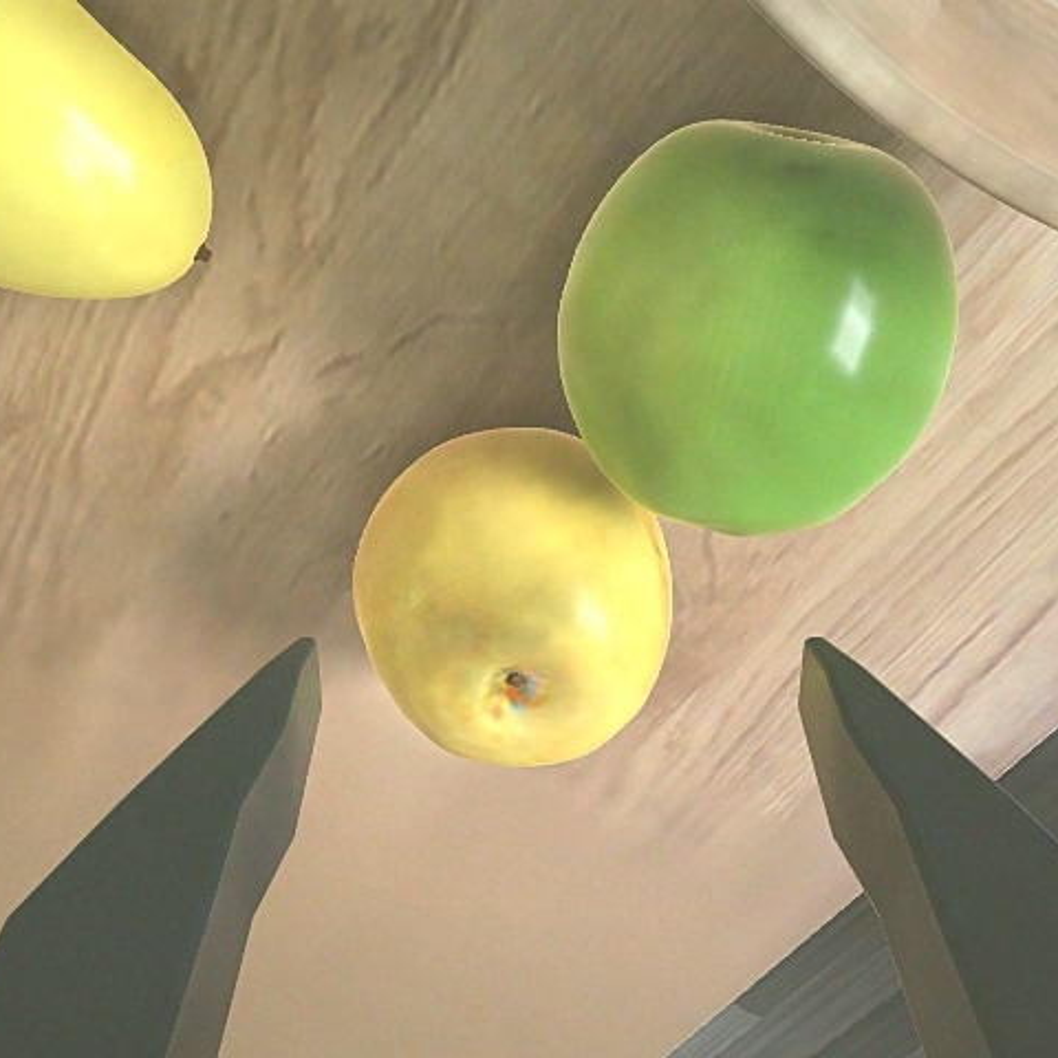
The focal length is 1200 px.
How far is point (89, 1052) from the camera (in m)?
0.121
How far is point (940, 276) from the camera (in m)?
0.222
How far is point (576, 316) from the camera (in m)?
0.232
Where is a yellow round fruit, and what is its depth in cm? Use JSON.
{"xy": [547, 609], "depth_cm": 24.8}
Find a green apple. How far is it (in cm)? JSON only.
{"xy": [807, 322], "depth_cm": 21.0}
